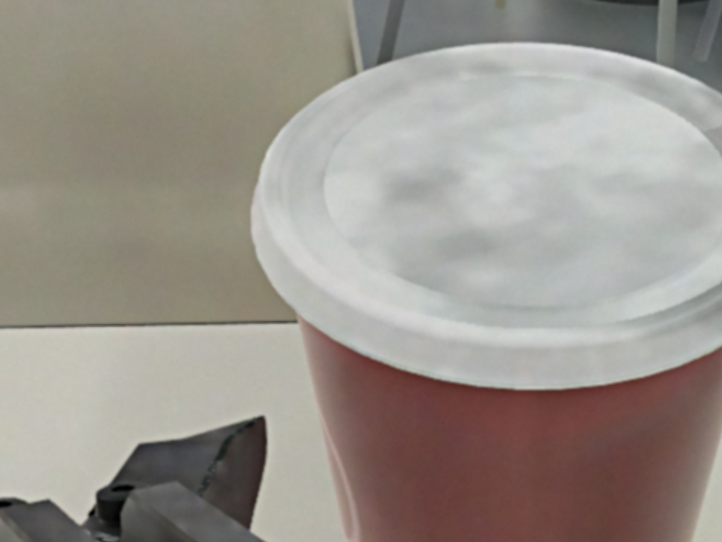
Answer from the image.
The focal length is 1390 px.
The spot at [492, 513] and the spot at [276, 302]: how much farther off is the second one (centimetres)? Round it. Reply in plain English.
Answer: With the spot at [492, 513] set to zero depth, the spot at [276, 302] sits at 53 cm.
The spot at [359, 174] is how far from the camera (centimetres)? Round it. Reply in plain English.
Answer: The distance between the lens and the spot at [359, 174] is 23 cm.
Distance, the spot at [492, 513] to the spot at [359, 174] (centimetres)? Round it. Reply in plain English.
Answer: Going straight from the spot at [492, 513] to the spot at [359, 174] covers 6 cm.
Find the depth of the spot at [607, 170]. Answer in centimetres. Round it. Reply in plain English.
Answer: The distance between the camera and the spot at [607, 170] comes out to 23 cm.
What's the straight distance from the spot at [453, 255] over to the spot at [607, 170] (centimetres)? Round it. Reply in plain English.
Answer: Measured in 3D, the distance from the spot at [453, 255] to the spot at [607, 170] is 3 cm.
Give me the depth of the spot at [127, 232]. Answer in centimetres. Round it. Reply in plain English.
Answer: In camera coordinates, the spot at [127, 232] has a depth of 72 cm.
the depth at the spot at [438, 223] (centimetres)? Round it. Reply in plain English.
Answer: The camera is separated from the spot at [438, 223] by 22 cm.
